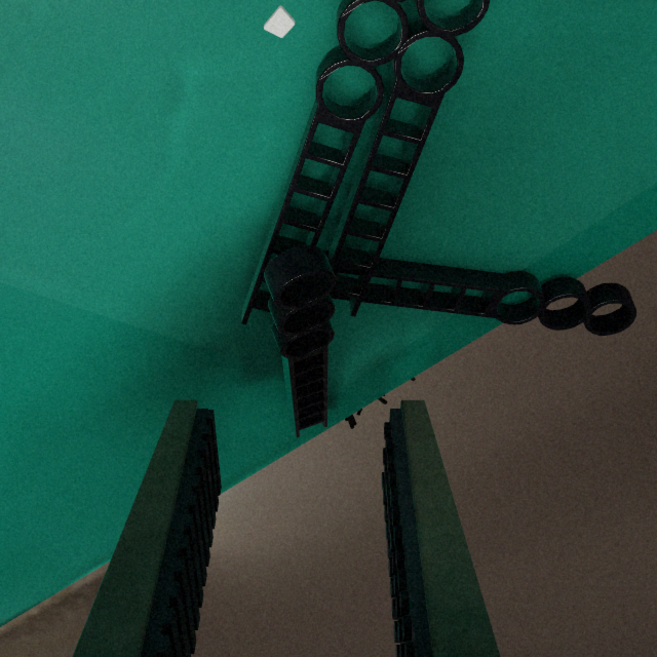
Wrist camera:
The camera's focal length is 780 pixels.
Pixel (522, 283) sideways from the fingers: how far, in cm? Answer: Right by 4.1 cm.
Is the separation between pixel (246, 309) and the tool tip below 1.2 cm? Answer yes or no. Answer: No.
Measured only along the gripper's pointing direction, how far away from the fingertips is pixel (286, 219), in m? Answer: About 0.005 m.
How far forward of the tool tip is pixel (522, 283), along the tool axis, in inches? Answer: About 0.6 in.
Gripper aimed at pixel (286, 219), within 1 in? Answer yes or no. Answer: No.
